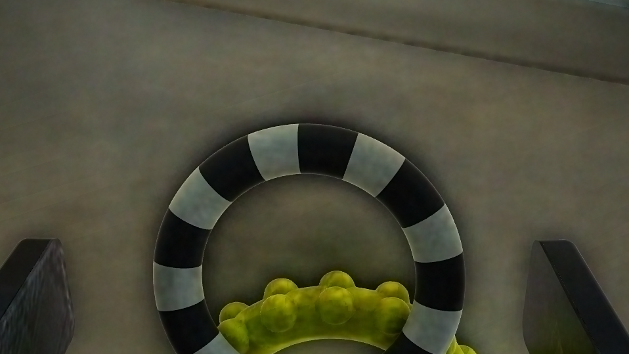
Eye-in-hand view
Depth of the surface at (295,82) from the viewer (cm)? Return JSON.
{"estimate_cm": 14}
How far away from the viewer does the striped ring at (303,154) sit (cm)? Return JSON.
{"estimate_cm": 13}
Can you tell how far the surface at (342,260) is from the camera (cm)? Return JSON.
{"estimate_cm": 16}
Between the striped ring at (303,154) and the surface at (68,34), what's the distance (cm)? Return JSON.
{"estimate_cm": 5}
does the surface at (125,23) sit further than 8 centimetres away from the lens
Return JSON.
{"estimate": true}
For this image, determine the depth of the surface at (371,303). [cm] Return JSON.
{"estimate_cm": 15}
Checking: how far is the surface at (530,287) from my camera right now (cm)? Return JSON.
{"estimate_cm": 14}
